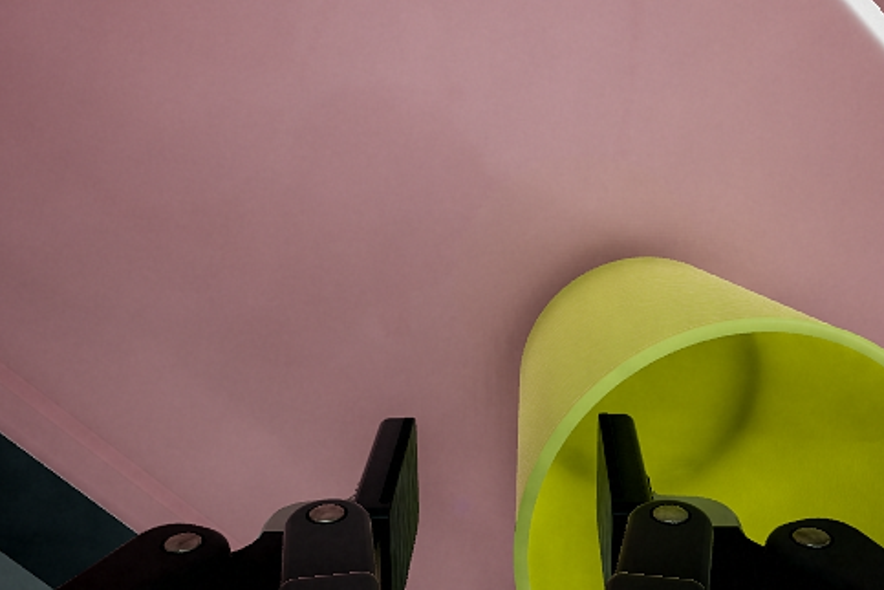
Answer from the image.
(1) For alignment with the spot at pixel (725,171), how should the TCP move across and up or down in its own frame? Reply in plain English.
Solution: Move 4.9 centimetres right and 4.3 centimetres up.
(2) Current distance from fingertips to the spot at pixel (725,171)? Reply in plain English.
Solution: 8.9 centimetres from the fingertips.
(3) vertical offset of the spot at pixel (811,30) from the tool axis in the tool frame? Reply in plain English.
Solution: The spot at pixel (811,30) is 7.4 centimetres up.
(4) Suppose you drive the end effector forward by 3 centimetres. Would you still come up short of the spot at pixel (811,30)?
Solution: Yes.
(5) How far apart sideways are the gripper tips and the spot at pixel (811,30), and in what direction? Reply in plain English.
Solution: From here, 6.7 centimetres right.
